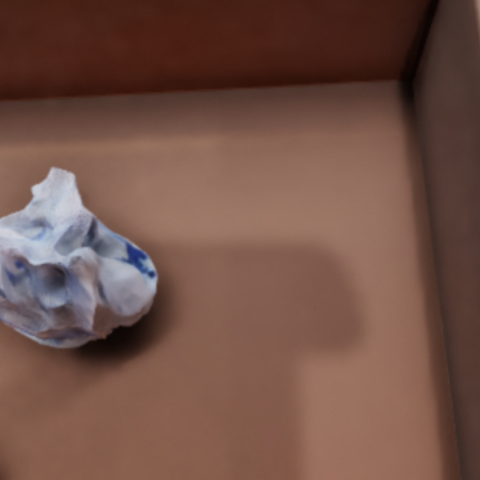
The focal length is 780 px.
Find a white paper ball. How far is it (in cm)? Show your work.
Location: (105, 281)
Opposite edges: (0, 219), (105, 334)
Span in the image = sqrt((105 - 0)^2 + (334 - 219)^2) = 156 px
Actual span ≈ 3.7 cm
Depth = focal length * actual span / span in the image = 780 * 3.7 / 156 = 18.5 cm
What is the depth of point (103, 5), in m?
0.18
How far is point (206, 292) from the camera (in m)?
0.20
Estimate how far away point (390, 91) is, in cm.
21.9
